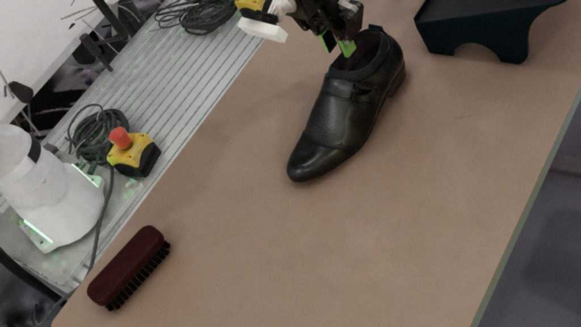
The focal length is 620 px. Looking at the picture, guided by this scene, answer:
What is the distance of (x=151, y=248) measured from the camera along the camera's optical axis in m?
0.938

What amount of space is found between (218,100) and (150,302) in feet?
1.897

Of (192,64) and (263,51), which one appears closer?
(263,51)

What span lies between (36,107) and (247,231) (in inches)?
63.79

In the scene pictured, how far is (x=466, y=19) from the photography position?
0.916m

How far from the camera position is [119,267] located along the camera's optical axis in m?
0.936

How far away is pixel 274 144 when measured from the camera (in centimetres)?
102.8

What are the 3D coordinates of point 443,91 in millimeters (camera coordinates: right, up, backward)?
(234, 110, -953)

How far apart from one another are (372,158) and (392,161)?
0.108 feet

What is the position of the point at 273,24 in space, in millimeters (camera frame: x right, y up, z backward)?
(-23, 181, -816)

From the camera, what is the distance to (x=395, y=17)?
3.631ft

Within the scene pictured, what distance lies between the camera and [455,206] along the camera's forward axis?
2.690 ft

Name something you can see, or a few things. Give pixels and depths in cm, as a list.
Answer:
- dark brown brush (129, 261): 93.5 cm
- emergency stop button (139, 146): 129.1 cm
- black shoe (325, 149): 92.8 cm

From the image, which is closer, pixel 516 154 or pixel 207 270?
pixel 516 154

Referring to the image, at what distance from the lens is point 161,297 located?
92.1 cm

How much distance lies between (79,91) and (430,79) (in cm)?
157.9

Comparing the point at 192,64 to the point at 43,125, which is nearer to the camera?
the point at 192,64

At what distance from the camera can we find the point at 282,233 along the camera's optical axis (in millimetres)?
906
